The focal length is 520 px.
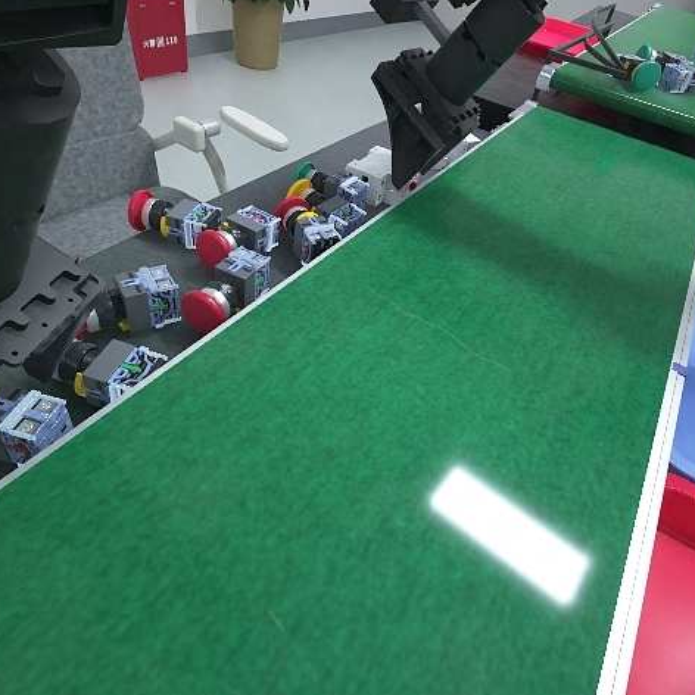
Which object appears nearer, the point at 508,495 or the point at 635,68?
the point at 508,495

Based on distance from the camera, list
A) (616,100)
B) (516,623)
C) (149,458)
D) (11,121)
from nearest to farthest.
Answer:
(11,121)
(516,623)
(149,458)
(616,100)

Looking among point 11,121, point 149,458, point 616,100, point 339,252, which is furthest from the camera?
point 616,100

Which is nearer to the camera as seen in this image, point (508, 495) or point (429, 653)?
point (429, 653)

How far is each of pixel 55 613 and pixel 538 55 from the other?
1.25m

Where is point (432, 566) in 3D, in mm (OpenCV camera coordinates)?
(39, 100, 239)

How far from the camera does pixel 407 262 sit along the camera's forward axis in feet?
1.36

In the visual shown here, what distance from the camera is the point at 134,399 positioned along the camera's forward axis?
283 mm

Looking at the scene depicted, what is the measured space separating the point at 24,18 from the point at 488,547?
0.27 metres

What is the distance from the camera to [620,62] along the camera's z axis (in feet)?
2.40

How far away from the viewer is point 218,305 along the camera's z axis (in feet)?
1.29

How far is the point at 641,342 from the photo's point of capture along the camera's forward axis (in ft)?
1.26

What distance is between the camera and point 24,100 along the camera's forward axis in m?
0.17

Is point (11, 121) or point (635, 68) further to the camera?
point (635, 68)

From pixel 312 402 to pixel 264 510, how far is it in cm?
7.1

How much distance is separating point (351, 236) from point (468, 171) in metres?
0.20

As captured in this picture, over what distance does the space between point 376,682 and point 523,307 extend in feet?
0.91

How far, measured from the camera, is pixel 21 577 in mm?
213

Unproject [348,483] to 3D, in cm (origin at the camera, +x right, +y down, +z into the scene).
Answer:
(0.0, 6.9, 26.4)

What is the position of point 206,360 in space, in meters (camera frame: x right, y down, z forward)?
(-0.083, 0.007, 0.310)

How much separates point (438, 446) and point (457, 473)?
0.02 meters

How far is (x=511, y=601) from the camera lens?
9.14 inches

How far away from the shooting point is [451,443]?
0.953 feet
